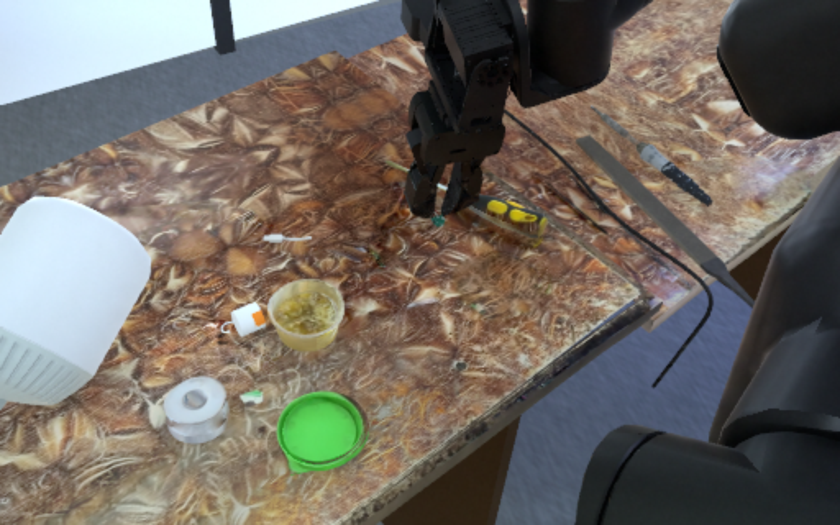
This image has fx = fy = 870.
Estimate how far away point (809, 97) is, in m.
0.381
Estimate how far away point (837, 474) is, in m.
0.310
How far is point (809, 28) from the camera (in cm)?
36.6
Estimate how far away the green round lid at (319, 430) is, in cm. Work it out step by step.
Physical size ≈ 8.0 cm
Opposite edges: (277, 437), (369, 424)
Size in pixels = √((369 - 277)² + (437 - 424)²) = 93 px
Distance = focal length · physical size / size in pixels = 870 · 8.0 / 93 = 74.8 cm
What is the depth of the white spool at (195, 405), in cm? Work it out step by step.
Physical size ≈ 5.7 cm
Opposite edges: (189, 379), (205, 441)
Size in pixels = √((205 - 189)² + (441 - 379)²) = 64 px
Distance = focal length · physical size / size in pixels = 870 · 5.7 / 64 = 77.5 cm
